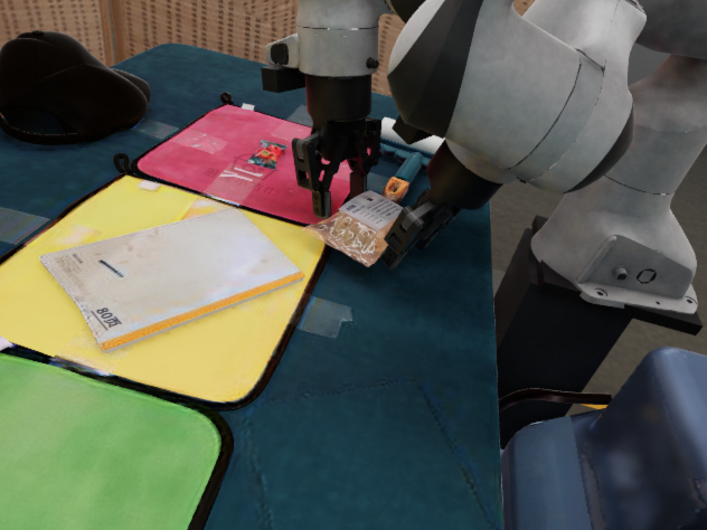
between the small red candy packet @ x=270, y=158 and the clear bagged package @ x=371, y=213 which is further from camera The small red candy packet
Please report the distance between the lens and the point at x=322, y=396. About 18.2in
Depth of the yellow towel @ x=233, y=348 from the viewer? About 19.1in
If I'm looking through this camera, how far away is the white notebook @ x=173, y=267? About 21.6in
The black cap @ x=41, y=105 — depth? About 27.0in
